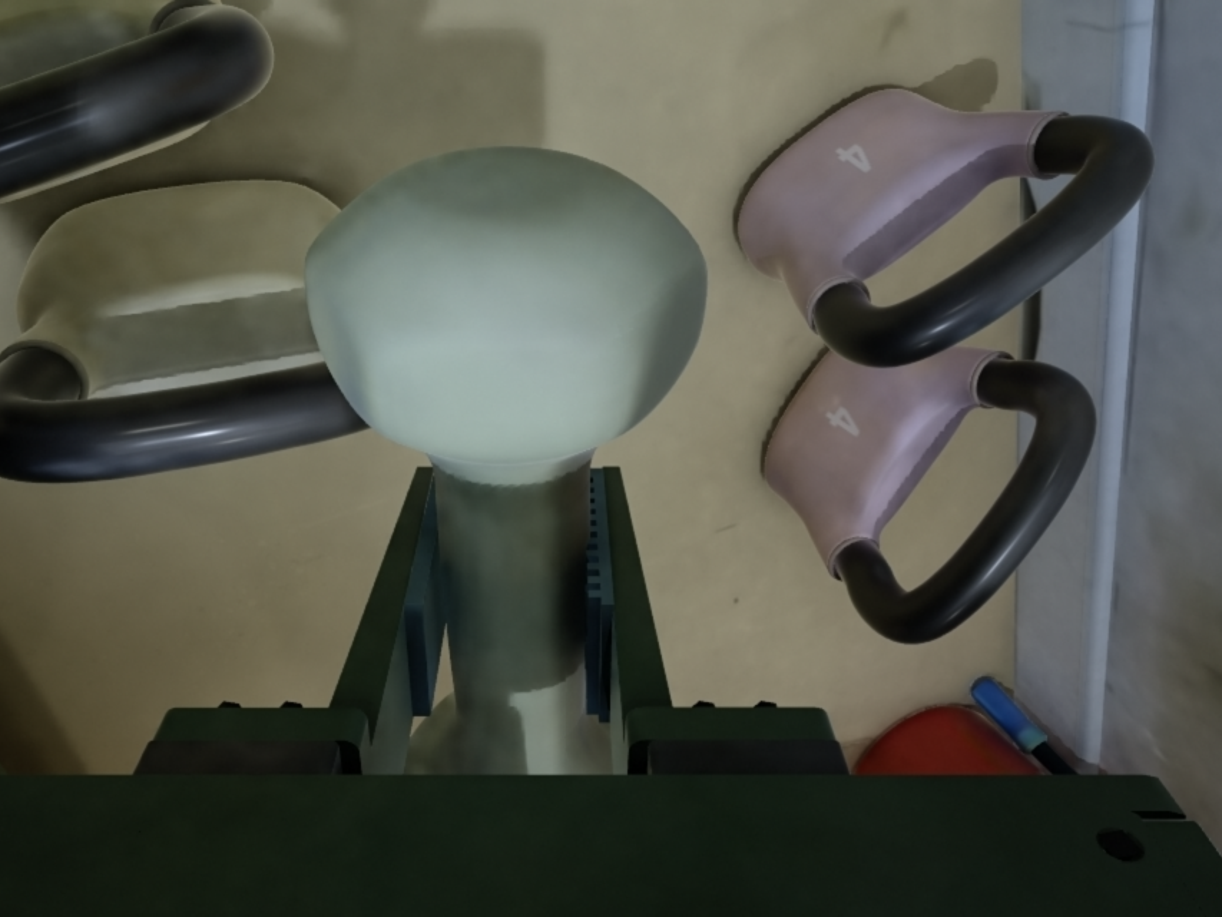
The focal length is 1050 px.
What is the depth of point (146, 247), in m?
0.407
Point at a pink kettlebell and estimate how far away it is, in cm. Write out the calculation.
Pixel: (844, 459)
Opposite edges: (833, 577), (1003, 351)
Span in the image = √((1003 - 833)² + (577 - 351)²) = 283 px
Actual span ≈ 14.7 cm
Depth = focal length · actual span / span in the image = 1050 · 14.7 / 283 = 54.5 cm
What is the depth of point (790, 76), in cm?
53.5
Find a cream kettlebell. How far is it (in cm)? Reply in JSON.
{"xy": [162, 358], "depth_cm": 39.1}
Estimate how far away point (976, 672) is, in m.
0.791
